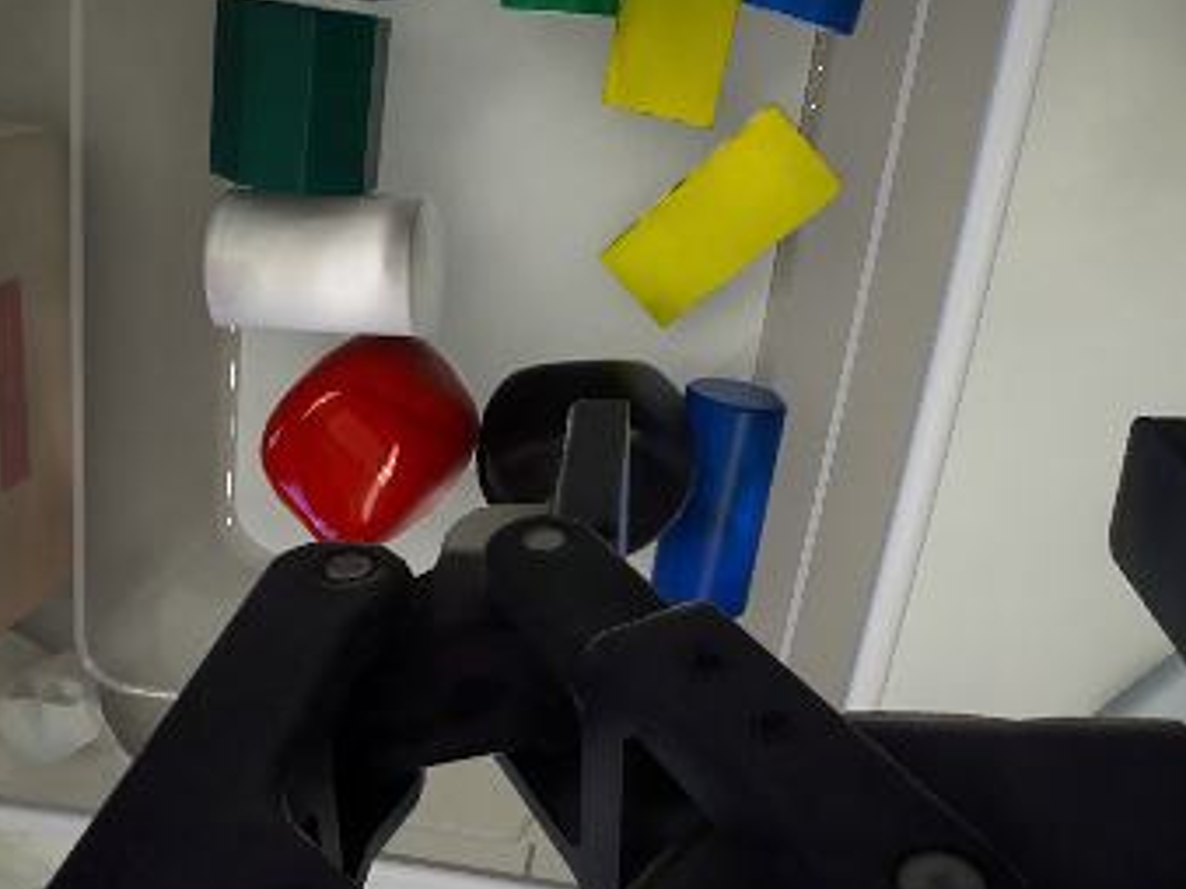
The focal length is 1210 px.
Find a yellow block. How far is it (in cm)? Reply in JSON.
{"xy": [676, 29], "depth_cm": 29.9}
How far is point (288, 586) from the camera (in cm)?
11.2
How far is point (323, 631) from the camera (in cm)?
10.5
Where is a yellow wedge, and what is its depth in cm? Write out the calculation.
Location: (753, 180)
Edges: (685, 178), (755, 258)
Span in the image = √((755 − 685)² + (258 − 178)²) = 106 px
Physical span ≈ 2.7 cm
Depth = focal length × physical span ÷ span in the image = 1210 × 2.7 ÷ 106 = 30.8 cm
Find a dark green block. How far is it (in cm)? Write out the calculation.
Location: (327, 117)
Edges: (288, 191), (305, 3)
Span in the image = √((305 − 288)² + (191 − 3)²) = 189 px
Physical span ≈ 4.4 cm
Depth = focal length × physical span ÷ span in the image = 1210 × 4.4 ÷ 189 = 28.2 cm
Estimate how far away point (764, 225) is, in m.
0.309
